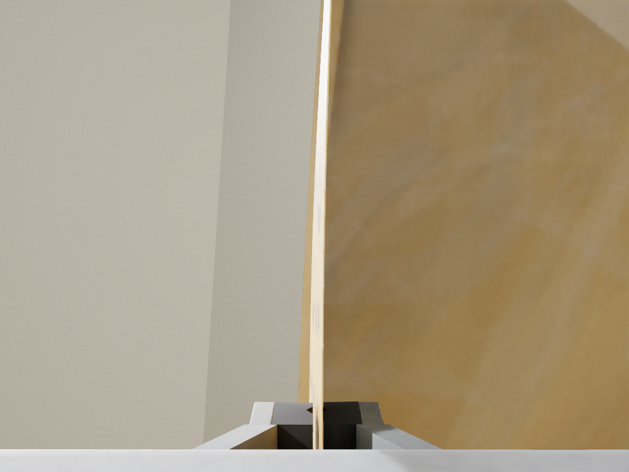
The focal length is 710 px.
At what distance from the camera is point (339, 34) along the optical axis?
0.985 ft

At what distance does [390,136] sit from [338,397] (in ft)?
0.414

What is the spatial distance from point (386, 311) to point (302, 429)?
0.183m

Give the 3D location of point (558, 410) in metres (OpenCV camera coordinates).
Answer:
(0.132, 0.095, 0.383)

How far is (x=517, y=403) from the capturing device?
0.374 m

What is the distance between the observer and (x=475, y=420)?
1.206 ft

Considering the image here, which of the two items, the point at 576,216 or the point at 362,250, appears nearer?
the point at 362,250

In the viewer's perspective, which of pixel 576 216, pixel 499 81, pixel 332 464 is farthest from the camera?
pixel 576 216

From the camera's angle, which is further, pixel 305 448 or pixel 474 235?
pixel 474 235

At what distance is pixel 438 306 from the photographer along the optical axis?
1.142 feet

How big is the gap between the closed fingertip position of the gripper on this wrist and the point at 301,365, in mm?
150

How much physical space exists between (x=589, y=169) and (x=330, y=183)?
0.134 m

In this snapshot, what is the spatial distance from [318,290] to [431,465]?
0.053 m

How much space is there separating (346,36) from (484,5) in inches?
2.59

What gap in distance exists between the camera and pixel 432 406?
1.173 ft

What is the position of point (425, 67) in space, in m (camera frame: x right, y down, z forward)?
(0.050, -0.076, 0.319)

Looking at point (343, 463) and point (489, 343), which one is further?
point (489, 343)

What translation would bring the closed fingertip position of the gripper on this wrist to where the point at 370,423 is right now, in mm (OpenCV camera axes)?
(12, -6, -20)

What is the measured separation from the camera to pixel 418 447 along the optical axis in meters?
0.146

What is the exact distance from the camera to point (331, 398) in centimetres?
33.8

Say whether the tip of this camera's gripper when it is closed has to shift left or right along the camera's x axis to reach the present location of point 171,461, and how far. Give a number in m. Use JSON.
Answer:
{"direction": "left", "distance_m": 0.025}

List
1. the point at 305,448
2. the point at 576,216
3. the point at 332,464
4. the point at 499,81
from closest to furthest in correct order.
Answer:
the point at 332,464 < the point at 305,448 < the point at 499,81 < the point at 576,216

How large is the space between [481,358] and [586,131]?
0.408 ft

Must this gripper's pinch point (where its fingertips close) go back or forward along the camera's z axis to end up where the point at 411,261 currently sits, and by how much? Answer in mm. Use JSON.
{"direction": "forward", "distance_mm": 157}

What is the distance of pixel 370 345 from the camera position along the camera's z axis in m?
0.340

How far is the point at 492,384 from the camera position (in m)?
0.367

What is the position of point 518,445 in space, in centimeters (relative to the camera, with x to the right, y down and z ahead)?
(10.9, 11.2, 37.9)
